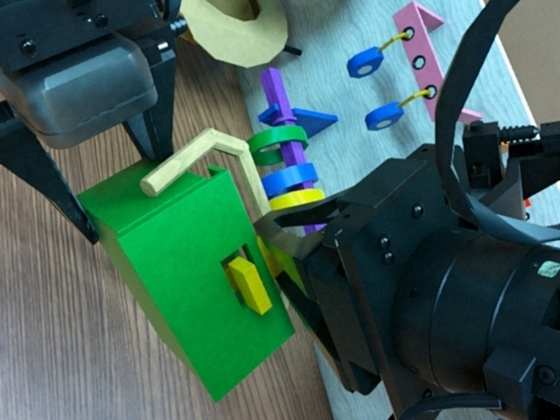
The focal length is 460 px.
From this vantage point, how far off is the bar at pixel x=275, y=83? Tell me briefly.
Somewhere near 42.9cm.
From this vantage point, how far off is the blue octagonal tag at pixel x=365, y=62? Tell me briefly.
Somewhere near 38.0cm.
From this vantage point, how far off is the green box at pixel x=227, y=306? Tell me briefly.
Somewhere near 22.8cm.
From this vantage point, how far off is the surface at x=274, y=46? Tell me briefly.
Somewhere near 47.2cm.
